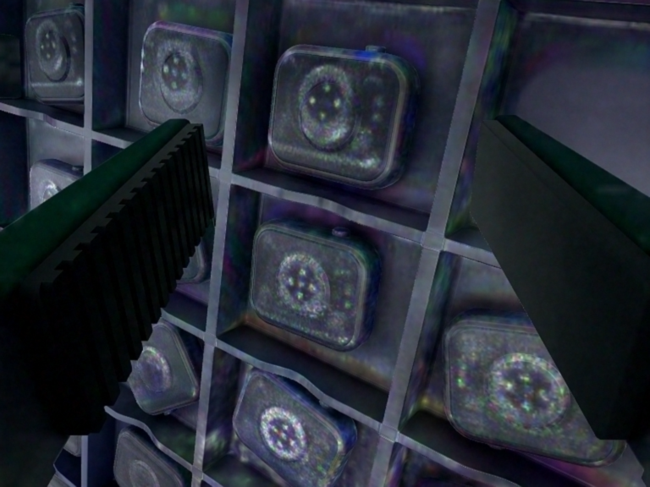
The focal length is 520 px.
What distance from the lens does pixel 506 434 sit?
0.145 metres

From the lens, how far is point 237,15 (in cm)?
16.1

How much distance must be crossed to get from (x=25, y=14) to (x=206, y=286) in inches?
6.28

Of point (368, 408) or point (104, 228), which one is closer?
point (104, 228)

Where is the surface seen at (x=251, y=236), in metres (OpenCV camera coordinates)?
(-0.027, -0.003, 0.193)

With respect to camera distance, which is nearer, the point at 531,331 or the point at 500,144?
the point at 500,144

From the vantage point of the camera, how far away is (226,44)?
17.2 centimetres

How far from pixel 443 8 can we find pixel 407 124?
1.29 inches

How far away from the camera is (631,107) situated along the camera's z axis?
0.406 feet

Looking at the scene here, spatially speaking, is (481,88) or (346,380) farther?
(346,380)

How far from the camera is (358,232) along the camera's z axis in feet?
0.559

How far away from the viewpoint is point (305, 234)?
169mm

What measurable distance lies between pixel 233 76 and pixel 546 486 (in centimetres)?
15.4

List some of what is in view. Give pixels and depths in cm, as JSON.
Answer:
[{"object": "watch", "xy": [362, 141], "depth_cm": 15.1}]

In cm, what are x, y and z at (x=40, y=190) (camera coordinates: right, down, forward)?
(-13.6, -2.5, 24.7)

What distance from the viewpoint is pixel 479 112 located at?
0.430 ft

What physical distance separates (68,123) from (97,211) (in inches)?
7.02

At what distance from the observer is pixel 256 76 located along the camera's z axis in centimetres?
17.0
